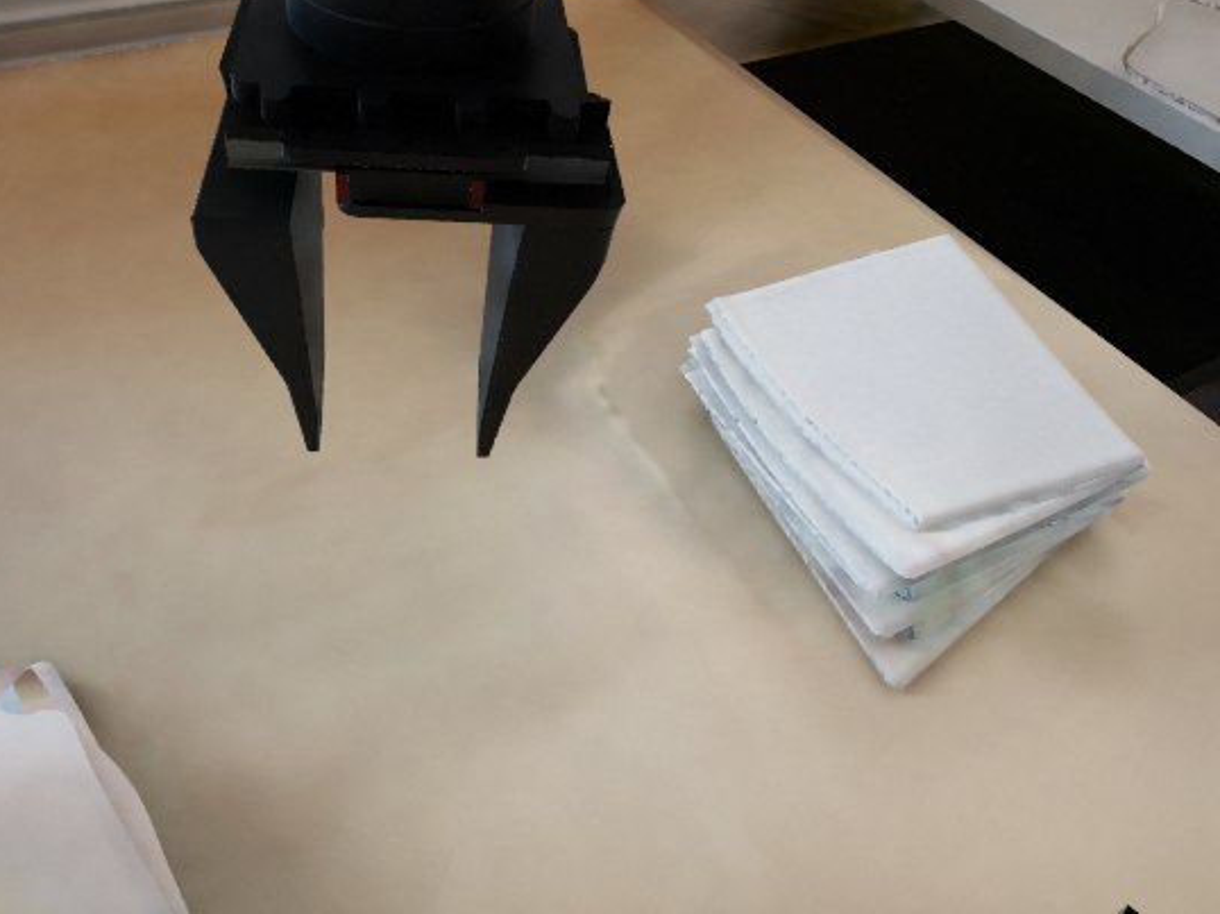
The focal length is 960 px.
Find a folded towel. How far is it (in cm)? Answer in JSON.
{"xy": [996, 447], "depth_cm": 43.5}
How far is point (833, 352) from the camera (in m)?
0.471
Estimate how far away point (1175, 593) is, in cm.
47.6
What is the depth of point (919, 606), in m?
0.438
